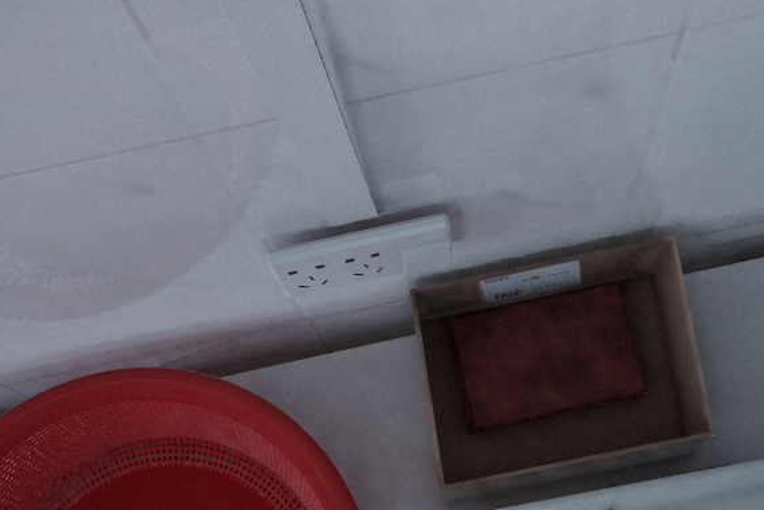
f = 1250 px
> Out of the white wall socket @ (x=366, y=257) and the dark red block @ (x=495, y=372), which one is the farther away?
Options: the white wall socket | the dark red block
the dark red block
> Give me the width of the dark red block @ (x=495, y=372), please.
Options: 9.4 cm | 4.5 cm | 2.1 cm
9.4 cm
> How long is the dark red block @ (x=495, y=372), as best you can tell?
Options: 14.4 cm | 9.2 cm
14.4 cm
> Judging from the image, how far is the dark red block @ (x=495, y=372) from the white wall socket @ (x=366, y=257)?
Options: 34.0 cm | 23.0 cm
23.0 cm
